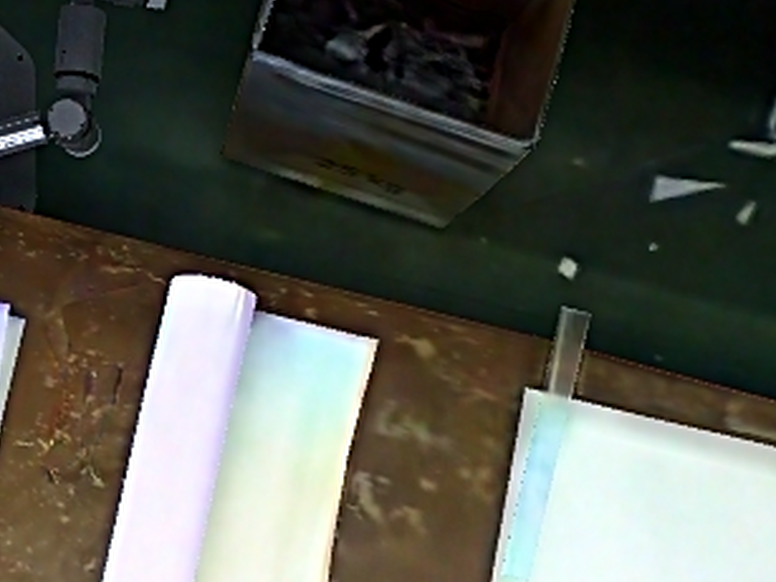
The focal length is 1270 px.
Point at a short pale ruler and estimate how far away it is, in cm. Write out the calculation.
Pixel: (567, 317)
Edges: (514, 576), (576, 310)
Apparent size = sqrt((576 - 514)**2 + (576 - 310)**2) = 273 px
True size ~ 49.9 cm
Depth = focal length * true size / apparent size = 1270 * 49.9 / 273 = 232.1 cm
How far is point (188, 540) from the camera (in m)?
2.004
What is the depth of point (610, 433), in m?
2.311
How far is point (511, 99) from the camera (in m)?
2.912
